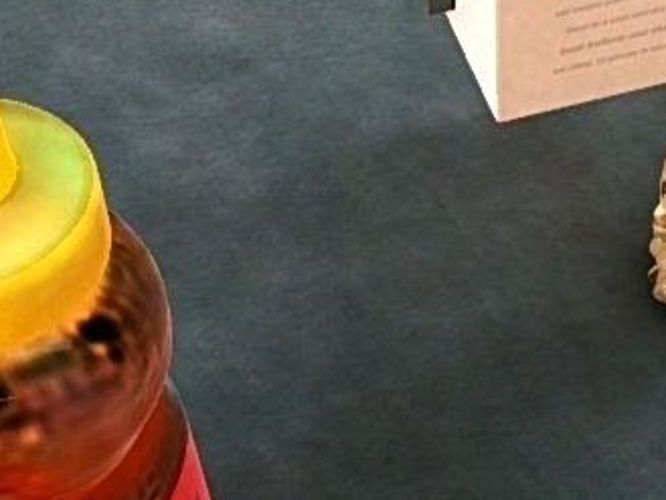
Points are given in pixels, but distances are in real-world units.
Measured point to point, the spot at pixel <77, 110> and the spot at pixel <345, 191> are 3 inches apart.
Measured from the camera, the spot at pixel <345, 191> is 20 inches away.
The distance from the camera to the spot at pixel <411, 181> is 20 inches.
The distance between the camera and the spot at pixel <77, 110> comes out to 21 inches.
